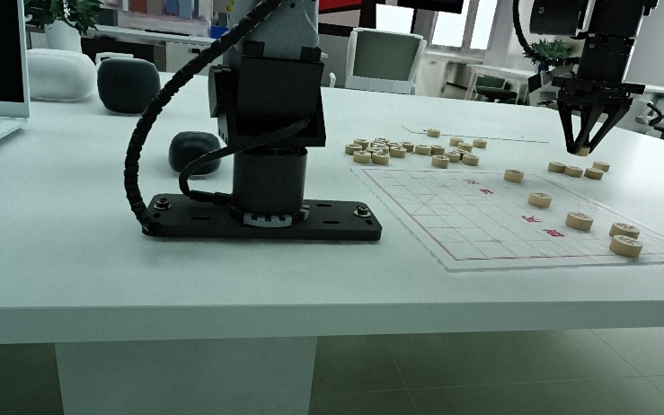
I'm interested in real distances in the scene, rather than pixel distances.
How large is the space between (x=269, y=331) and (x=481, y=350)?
4.375ft

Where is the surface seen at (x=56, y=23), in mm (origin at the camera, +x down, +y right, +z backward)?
(-453, -681, -1098)

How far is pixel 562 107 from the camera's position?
62.7 centimetres

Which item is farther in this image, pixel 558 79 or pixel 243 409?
pixel 243 409

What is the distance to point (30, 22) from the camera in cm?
108.9

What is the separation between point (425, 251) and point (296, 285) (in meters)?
0.130

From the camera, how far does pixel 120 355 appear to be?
27.43 inches

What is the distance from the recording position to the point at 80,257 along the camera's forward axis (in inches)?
12.33

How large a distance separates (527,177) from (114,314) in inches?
22.51

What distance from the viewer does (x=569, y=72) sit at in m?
0.637

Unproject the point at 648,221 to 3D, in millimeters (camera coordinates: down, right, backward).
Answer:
(16, 374, -530)

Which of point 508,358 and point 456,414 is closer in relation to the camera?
point 456,414

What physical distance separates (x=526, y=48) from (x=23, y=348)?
1425mm

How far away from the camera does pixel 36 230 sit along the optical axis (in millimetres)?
342

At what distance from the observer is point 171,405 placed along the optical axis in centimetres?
75.1

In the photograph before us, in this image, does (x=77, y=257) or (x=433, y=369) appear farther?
(x=433, y=369)

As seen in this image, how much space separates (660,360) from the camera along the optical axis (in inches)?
59.74
